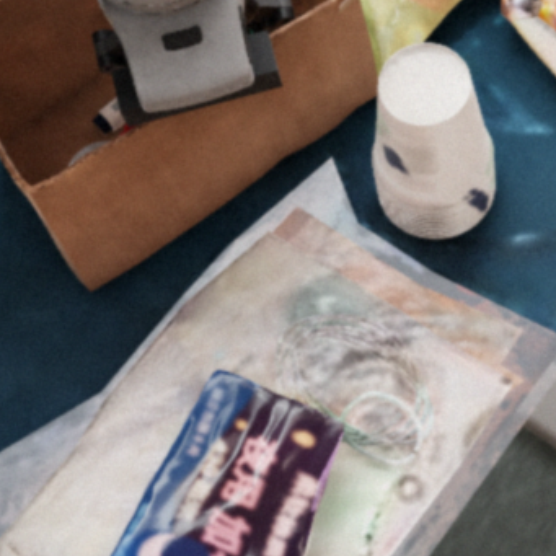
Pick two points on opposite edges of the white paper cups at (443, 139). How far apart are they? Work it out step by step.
True size: about 7.2 cm
Opposite edges: (373, 144), (490, 137)
Apparent size = sqrt((490 - 373)^2 + (144 - 137)^2) = 117 px
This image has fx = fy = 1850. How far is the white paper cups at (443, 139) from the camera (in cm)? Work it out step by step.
Depth = focal length * true size / apparent size = 1850 * 7.2 / 117 = 113.8 cm
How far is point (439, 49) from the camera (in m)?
1.068
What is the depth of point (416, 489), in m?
1.099
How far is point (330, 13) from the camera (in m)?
1.081
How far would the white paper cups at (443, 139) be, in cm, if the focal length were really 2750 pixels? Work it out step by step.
Depth = focal length * true size / apparent size = 2750 * 7.2 / 117 = 169.2 cm
